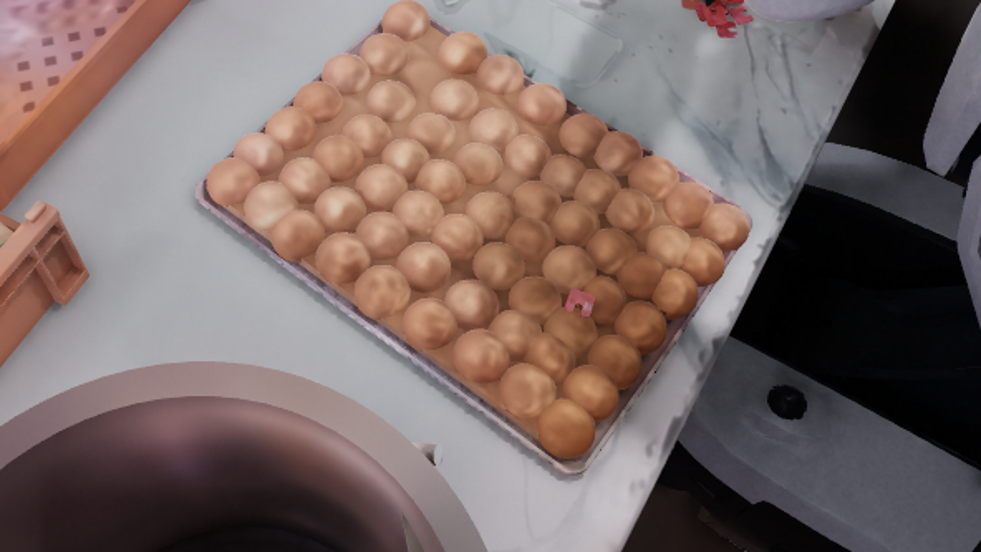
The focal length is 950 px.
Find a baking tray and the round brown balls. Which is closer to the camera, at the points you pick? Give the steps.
Baking tray: at (574, 468), depth: about 79.9 cm
Round brown balls: at (458, 231), depth: about 88.1 cm
Depths: 79.9 < 88.1
Closer to the camera: baking tray
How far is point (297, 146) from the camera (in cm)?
93.1
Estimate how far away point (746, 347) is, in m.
1.268
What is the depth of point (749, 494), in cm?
124.0
